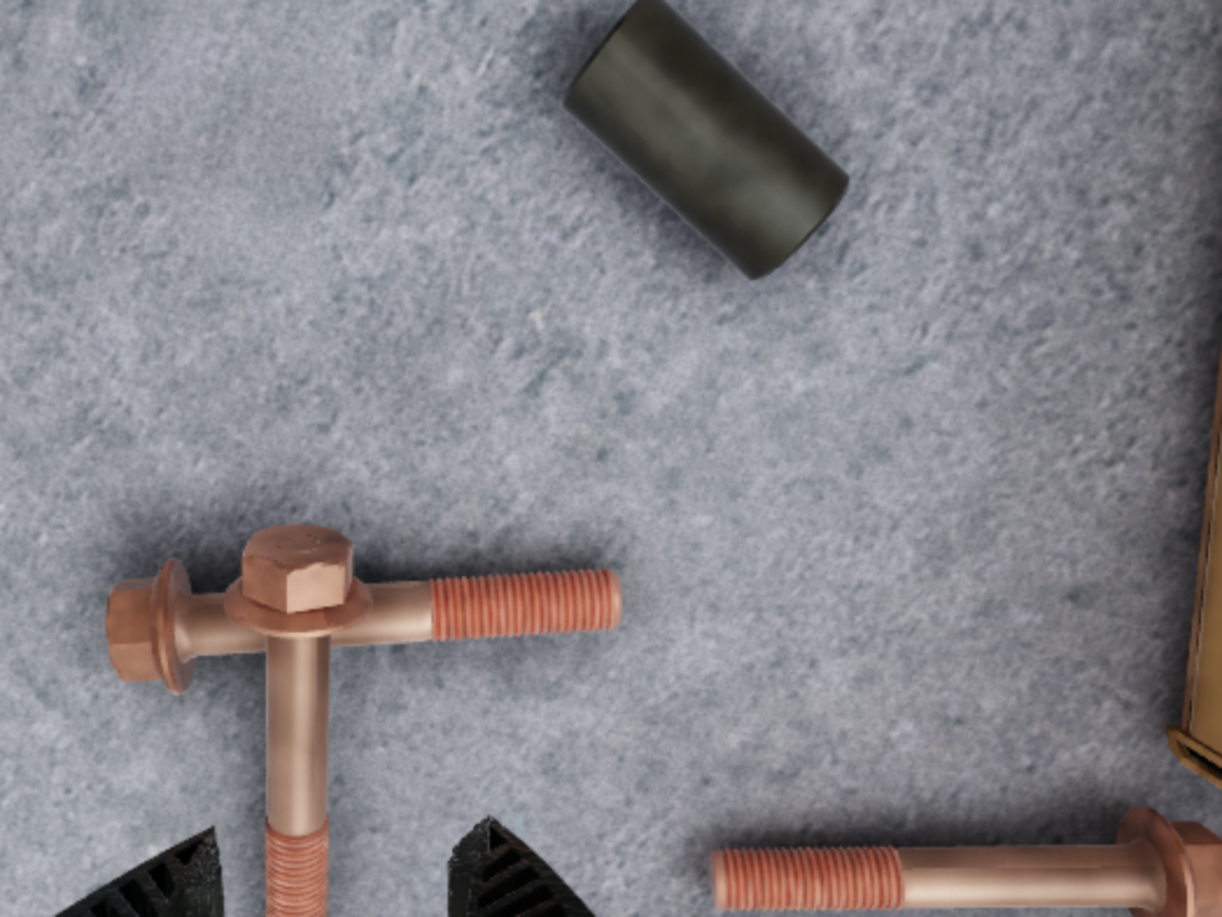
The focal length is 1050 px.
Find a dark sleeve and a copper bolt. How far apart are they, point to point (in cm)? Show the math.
Dark sleeve: pixel (672, 115), depth: about 13.1 cm
Copper bolt: pixel (290, 570), depth: about 13.4 cm
Gap across the image: about 7.5 cm
Depth gap = 13.4 - 13.1 = 0.3 cm
Total distance = sqrt(gap across the image^2 + depth gap^2) = sqrt(7.5^2 + 0.3^2) = 7.5 cm
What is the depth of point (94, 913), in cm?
10.6
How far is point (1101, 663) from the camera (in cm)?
16.3
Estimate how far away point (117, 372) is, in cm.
15.7
